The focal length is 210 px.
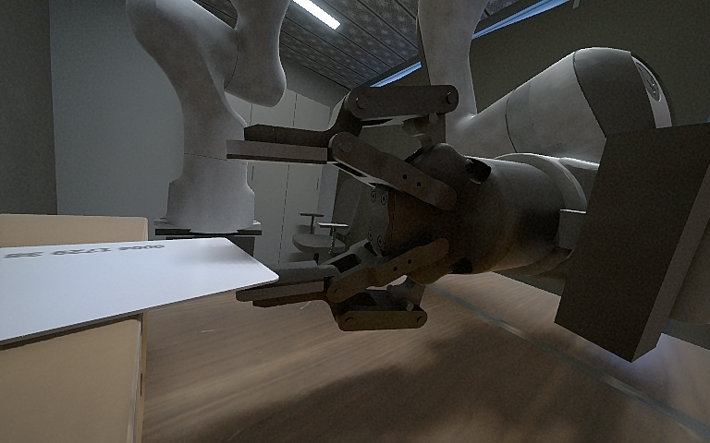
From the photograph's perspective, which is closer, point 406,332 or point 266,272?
point 266,272

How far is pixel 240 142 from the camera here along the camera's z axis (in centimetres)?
7.5

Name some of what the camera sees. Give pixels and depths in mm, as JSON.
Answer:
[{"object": "white card", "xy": [78, 296], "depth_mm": 45}]

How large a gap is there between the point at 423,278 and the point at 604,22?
192.0cm

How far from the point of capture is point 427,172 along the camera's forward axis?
0.354 feet

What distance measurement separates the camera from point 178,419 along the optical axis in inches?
3.98

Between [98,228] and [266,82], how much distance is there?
448 mm

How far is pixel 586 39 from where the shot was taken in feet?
3.718

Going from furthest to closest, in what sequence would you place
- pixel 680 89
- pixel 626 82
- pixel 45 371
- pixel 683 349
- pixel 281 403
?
pixel 680 89 > pixel 683 349 > pixel 626 82 > pixel 281 403 > pixel 45 371

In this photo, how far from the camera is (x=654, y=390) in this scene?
0.553 ft

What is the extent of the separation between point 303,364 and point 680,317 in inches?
7.48

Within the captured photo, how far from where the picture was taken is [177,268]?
0.211ft

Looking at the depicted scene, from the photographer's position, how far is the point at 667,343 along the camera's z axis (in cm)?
24.8

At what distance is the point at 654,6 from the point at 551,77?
5.657 feet

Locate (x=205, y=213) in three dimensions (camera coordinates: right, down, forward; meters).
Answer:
(-0.279, -0.015, 0.390)

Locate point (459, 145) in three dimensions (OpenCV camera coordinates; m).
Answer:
(0.122, -0.090, 0.246)

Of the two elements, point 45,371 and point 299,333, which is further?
point 299,333

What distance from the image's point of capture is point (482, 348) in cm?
18.8
